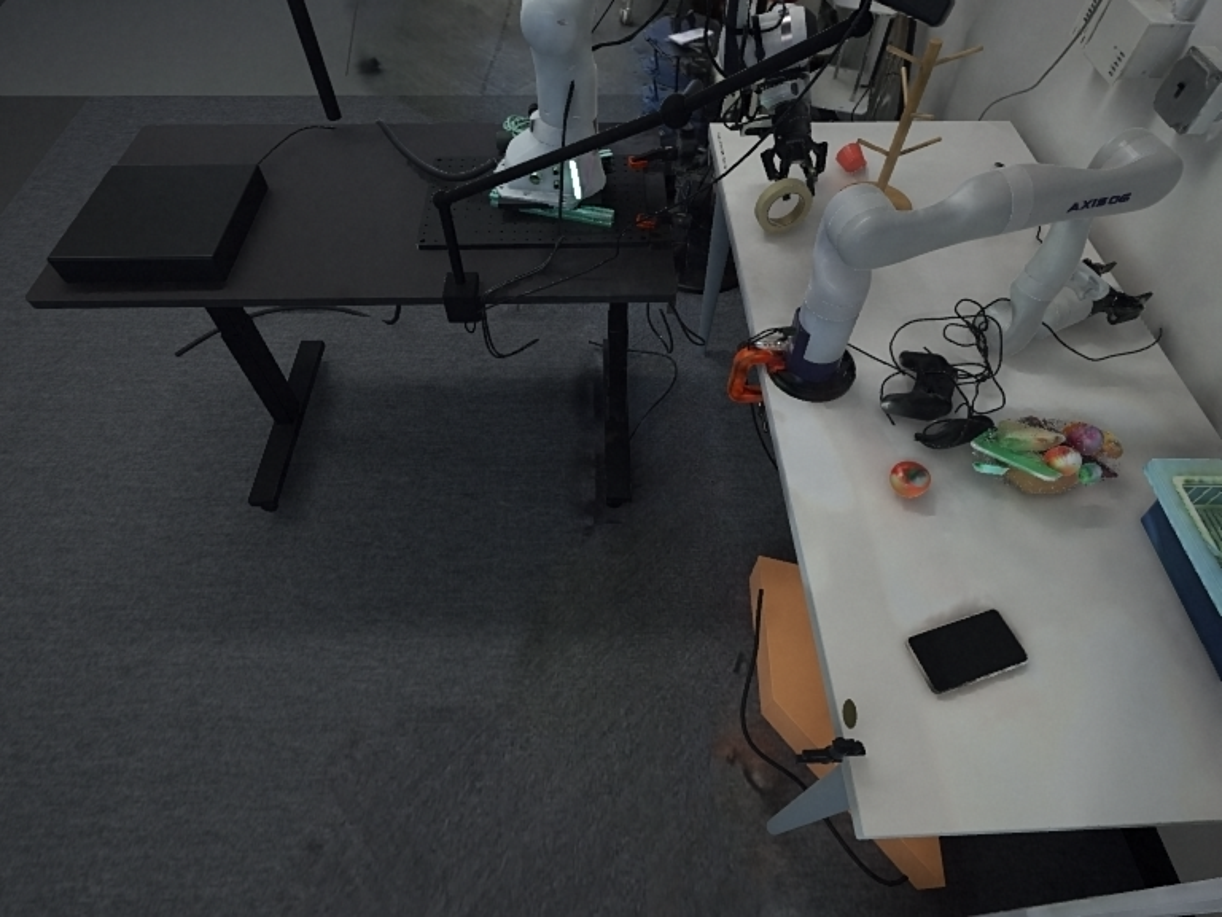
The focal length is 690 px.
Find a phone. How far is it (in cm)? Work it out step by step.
Position in the image: (965, 659)
Edges: (956, 620), (976, 681)
Size in the image = √((976 − 956)² + (681 − 620)²) = 64 px
Real size ≈ 8.4 cm
Depth = focal length × real size / size in the image = 690 × 8.4 / 64 = 90.6 cm
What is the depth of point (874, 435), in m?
1.166
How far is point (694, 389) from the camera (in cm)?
217.4
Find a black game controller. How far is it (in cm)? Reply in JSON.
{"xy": [922, 406], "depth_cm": 114.7}
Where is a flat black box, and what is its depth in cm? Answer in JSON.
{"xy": [183, 228], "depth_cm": 128.1}
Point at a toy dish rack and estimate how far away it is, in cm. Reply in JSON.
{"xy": [1181, 481], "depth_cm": 99.2}
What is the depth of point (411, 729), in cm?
158.6
